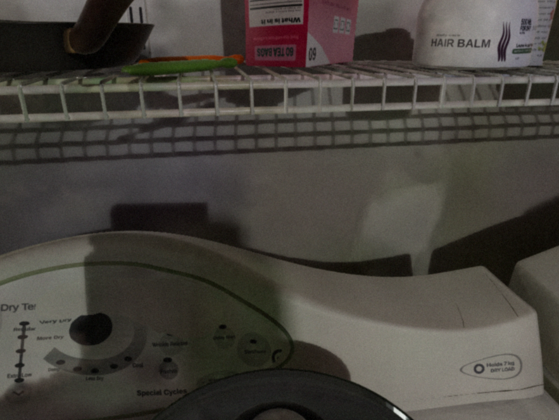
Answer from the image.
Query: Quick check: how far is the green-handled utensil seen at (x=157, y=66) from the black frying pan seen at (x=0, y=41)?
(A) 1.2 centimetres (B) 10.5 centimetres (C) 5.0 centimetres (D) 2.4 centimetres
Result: B
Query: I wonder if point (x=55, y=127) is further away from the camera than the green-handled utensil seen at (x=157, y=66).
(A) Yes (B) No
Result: A
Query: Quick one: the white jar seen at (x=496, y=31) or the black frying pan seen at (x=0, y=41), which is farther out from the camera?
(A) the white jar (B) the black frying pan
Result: A
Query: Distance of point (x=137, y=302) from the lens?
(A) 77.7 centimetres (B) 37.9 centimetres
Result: B
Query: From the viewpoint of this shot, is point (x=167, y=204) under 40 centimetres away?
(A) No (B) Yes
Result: A
